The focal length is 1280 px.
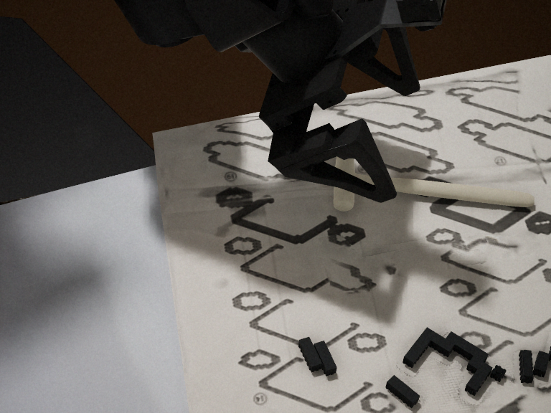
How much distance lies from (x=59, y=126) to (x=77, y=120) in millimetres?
24

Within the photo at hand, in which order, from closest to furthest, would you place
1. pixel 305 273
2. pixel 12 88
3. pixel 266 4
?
pixel 266 4, pixel 305 273, pixel 12 88

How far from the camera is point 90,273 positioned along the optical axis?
0.872 metres

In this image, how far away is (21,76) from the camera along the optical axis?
5.488 feet

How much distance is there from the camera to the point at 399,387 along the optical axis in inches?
32.36

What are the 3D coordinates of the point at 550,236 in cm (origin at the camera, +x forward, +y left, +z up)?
(91.4, -19.7, -2.2)

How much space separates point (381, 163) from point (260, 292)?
123 millimetres

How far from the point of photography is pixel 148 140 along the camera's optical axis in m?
1.948

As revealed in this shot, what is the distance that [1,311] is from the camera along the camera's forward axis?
0.849 metres

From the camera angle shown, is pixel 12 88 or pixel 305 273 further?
pixel 12 88

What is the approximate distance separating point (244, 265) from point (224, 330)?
55mm

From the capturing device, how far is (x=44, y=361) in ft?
2.717

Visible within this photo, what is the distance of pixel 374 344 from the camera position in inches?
33.45

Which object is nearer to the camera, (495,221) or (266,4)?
(266,4)

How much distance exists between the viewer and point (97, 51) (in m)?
2.056

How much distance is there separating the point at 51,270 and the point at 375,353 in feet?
0.744

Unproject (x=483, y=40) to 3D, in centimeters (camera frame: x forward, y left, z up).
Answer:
(212.5, -34.5, 27.6)
